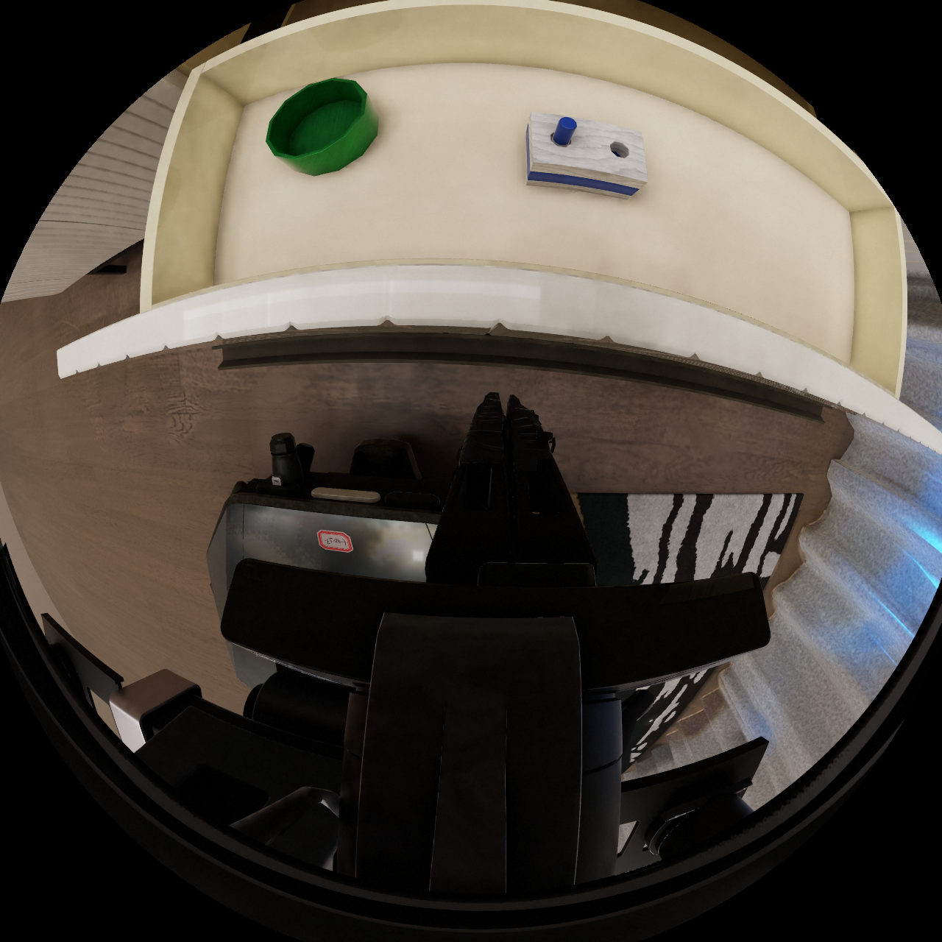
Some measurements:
Horizontally, the small rectangular block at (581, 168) is offset from the gripper to the right.
Counting only the direction the gripper points, the cabinet drawer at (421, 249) is ahead of the jaw tips by 4.6 inches.
From the hand's current position, the cabinet drawer is to the left.
The straight-line distance between the gripper tips and the green round container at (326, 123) is 9.0 inches.
The fingertips lie closer to one of the surface at (385, 569) and the surface at (597, 163): the surface at (597, 163).
Right now, the surface at (236, 531) is 13.1 inches from the gripper tips.
